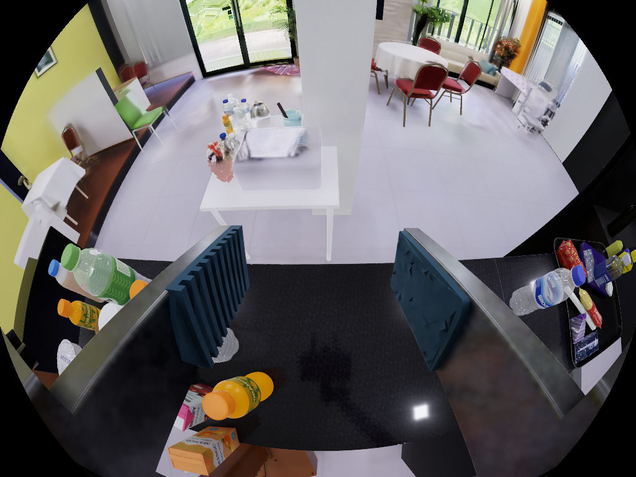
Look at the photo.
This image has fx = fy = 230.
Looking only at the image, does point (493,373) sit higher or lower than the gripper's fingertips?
Lower.
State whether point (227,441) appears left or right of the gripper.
Left.
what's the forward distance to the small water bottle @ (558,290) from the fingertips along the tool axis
0.093 m.
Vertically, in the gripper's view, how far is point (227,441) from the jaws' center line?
Down 0.312 m.
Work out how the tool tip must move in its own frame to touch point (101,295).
Left 0.278 m / down 0.103 m / forward 0.079 m.
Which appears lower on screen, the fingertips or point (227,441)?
Point (227,441).
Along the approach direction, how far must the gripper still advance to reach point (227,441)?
0.023 m.
